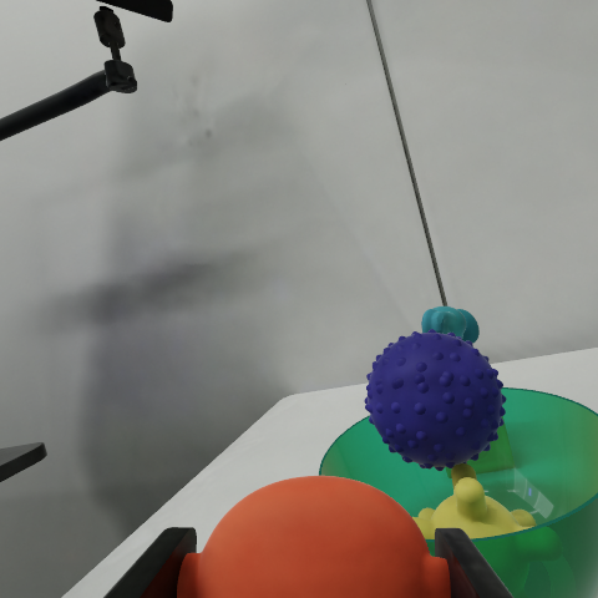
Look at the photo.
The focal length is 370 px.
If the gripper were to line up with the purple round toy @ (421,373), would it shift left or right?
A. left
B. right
B
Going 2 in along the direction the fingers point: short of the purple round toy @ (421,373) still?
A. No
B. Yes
B
